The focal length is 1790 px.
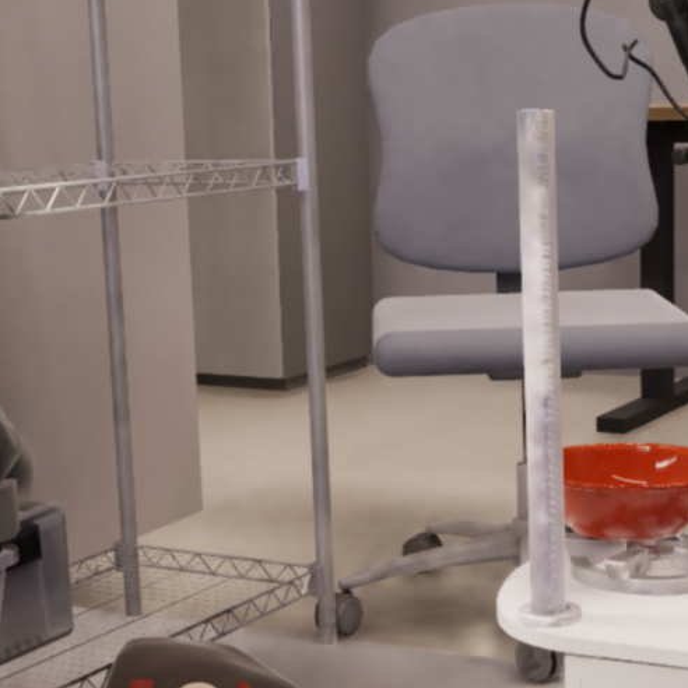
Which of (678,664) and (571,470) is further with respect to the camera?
(571,470)

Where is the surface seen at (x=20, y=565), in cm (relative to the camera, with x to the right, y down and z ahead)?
(-41.1, 28.2, 228.0)

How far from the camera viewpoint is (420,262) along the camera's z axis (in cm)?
292.1

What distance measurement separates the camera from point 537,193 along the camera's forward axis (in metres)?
1.20

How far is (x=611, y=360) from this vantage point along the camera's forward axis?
2.50 meters

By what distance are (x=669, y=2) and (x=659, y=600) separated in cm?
66.0

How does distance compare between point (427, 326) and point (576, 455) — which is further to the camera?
point (427, 326)

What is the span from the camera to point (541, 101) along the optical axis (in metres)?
2.90

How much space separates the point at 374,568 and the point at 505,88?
80.9 centimetres

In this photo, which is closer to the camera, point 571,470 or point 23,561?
point 571,470

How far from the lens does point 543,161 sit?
119.8 cm

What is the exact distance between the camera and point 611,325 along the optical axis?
251.3 cm

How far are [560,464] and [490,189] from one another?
170.7cm

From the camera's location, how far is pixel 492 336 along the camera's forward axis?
8.207 feet

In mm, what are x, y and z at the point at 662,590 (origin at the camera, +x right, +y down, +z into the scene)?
(233, 181, 1297)

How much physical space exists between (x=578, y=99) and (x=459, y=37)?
0.719 feet

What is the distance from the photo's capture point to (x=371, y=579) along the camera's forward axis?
2.71 meters
